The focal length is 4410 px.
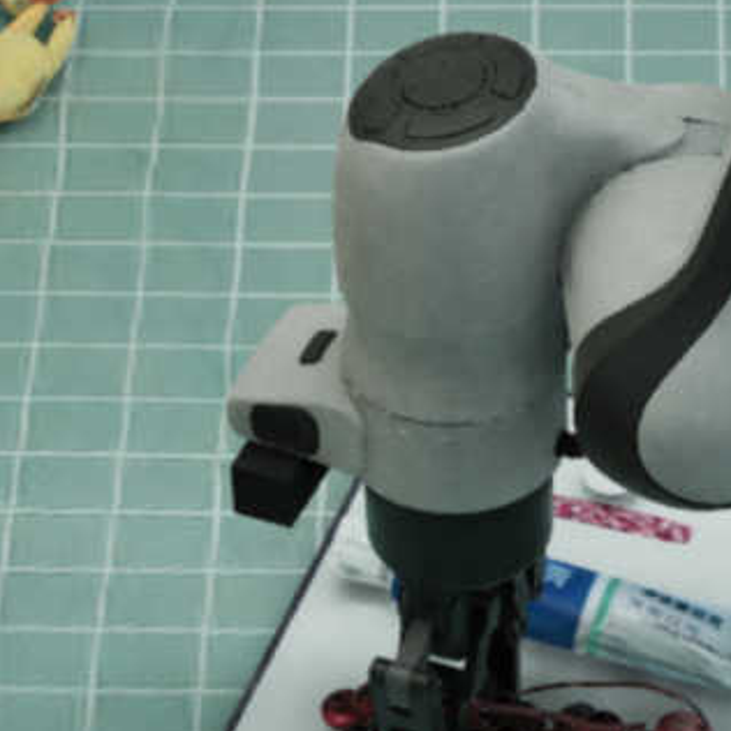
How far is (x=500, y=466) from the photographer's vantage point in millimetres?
1688

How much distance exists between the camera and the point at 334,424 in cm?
170.3

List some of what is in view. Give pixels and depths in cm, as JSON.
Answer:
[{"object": "pink patterned card", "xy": [572, 505], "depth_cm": 197.0}]

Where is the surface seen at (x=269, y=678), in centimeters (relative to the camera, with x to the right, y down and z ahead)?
(-4.1, 13.5, 189.1)

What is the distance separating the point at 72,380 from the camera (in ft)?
6.742

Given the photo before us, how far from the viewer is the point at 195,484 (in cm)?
199.8

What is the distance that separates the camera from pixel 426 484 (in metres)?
1.692

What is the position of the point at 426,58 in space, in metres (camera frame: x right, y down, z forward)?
(0.023, -0.113, 1.632)

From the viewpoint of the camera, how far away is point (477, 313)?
1636mm

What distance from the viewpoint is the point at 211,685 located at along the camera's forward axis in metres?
1.899

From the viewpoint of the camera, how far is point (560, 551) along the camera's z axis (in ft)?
6.388
